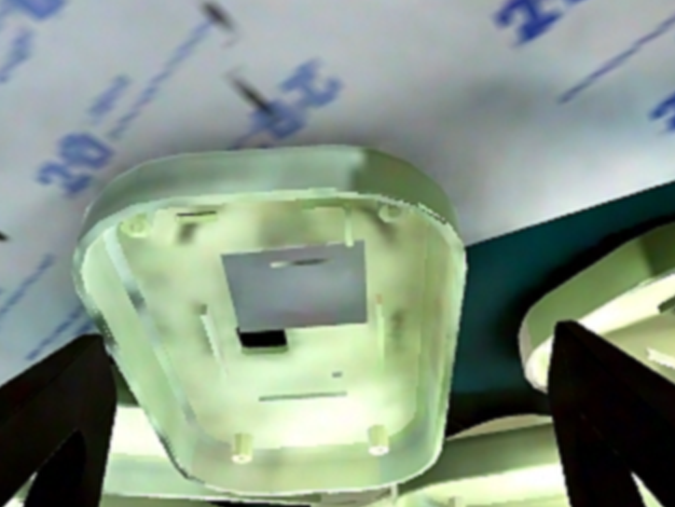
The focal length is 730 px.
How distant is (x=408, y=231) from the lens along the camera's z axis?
11.3 centimetres

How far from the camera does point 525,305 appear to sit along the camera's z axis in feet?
0.49

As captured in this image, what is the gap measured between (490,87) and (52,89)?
0.181ft

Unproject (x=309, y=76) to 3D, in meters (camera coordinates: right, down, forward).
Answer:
(-0.003, -0.022, 0.091)

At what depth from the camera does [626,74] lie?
92 mm

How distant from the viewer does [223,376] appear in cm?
14.1

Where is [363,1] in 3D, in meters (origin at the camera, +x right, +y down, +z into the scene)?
(0.003, -0.029, 0.082)

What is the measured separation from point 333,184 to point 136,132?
1.10 inches

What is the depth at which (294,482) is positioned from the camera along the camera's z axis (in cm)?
16.8

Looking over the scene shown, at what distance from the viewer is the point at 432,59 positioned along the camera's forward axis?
8.9 centimetres

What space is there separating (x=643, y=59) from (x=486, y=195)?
30mm

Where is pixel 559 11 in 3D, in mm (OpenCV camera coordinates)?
(26, -28, 84)

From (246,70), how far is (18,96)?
29 mm

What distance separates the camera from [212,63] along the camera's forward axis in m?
0.09

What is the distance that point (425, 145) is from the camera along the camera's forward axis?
10.1 centimetres

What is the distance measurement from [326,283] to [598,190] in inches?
1.76

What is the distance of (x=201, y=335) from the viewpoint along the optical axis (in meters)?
0.13
